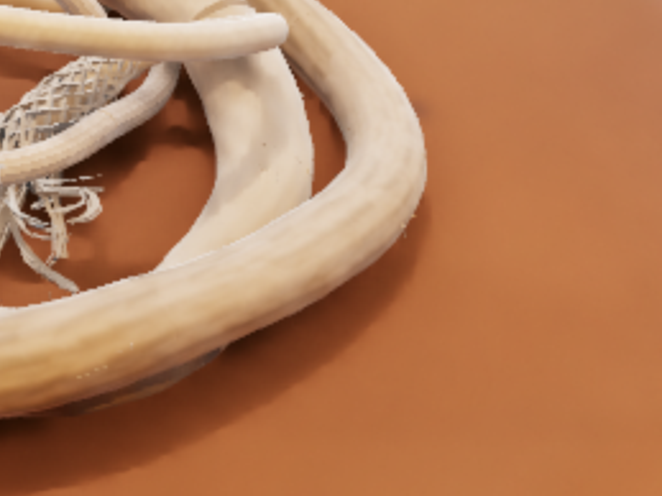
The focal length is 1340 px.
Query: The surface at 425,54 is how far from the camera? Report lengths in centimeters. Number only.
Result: 28.7
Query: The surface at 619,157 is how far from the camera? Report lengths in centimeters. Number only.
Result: 27.0
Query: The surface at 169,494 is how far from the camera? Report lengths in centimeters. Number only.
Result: 19.8
